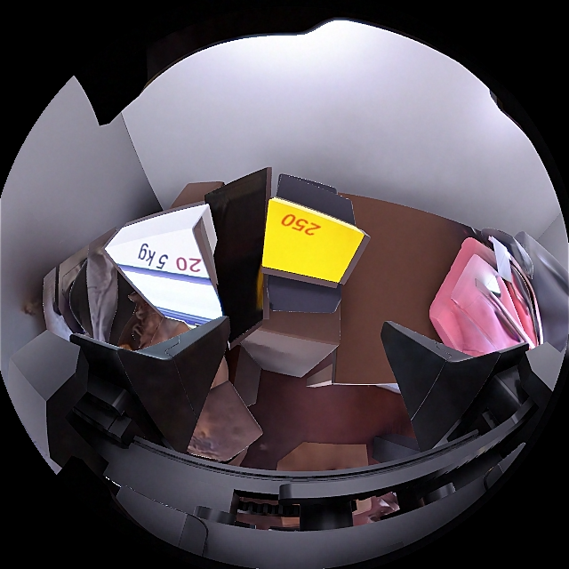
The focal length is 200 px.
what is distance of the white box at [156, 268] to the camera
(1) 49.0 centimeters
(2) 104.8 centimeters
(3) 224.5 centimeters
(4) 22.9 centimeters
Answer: 4
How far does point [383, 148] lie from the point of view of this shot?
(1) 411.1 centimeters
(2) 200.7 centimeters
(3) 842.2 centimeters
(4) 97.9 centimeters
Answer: 4
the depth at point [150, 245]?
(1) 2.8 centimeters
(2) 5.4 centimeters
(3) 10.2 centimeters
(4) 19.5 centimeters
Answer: 4
